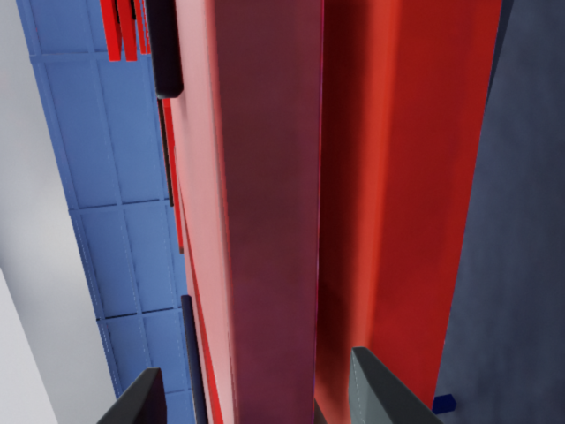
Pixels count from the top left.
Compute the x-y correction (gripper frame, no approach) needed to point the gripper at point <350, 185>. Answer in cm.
Go 2.1 centimetres right and 3.2 centimetres up.
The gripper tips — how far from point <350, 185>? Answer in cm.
About 4.6 centimetres straight-line.
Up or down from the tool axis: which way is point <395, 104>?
It's up in the gripper's frame.
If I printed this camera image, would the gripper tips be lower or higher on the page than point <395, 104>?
The gripper tips are lower in the camera image.
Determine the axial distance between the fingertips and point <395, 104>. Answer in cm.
I'd say 0.9 centimetres.
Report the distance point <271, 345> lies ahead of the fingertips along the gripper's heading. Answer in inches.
0.5 inches in the pointing direction.
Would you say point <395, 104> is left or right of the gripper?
Hmm, right.
